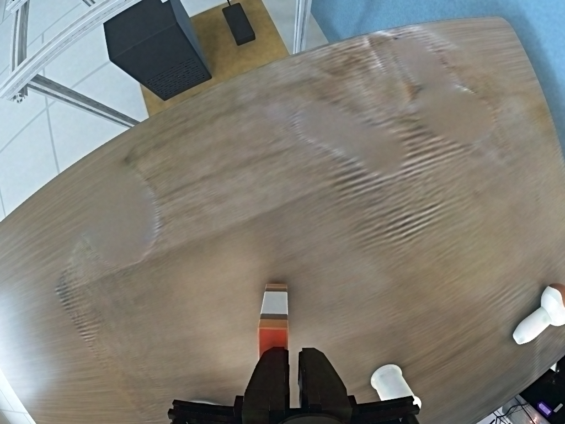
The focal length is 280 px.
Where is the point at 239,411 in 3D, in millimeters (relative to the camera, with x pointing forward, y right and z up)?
(89, -16, -77)

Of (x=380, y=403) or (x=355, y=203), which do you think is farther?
(x=355, y=203)

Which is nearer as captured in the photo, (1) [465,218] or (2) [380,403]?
(2) [380,403]

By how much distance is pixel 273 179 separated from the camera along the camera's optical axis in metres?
0.202

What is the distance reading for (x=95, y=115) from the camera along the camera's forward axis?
44.3 cm

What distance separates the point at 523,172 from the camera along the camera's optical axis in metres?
0.199

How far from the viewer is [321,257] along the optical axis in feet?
0.673

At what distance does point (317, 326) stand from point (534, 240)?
235mm

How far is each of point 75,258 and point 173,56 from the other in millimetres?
515

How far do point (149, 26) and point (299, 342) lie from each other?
58.9cm

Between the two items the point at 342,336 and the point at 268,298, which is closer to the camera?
the point at 268,298

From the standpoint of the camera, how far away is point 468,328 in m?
0.209

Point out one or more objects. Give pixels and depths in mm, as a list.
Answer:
- mushroom [553,297]: 179 mm

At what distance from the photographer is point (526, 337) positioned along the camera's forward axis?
0.187 m

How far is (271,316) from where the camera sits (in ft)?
0.484

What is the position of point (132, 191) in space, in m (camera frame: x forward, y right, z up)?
(0.203, -0.120, 0.017)

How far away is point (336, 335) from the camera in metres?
0.209

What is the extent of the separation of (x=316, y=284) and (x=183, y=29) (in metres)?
0.564
